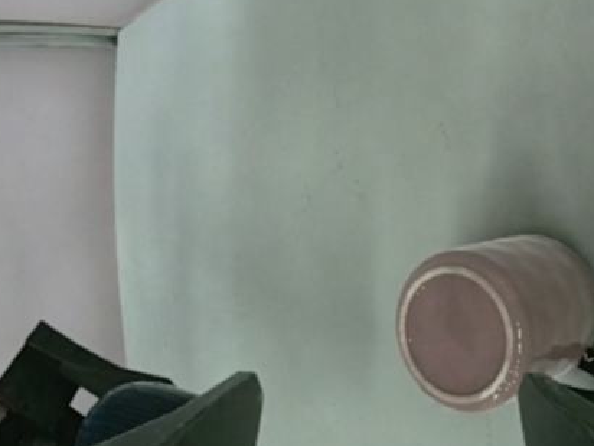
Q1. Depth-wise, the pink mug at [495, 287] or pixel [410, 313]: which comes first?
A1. The pink mug at [495, 287].

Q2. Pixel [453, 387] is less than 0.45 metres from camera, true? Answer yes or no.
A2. Yes.

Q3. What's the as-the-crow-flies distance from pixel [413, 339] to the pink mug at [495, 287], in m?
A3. 0.061 metres.

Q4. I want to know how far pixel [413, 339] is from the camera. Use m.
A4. 0.281 metres.

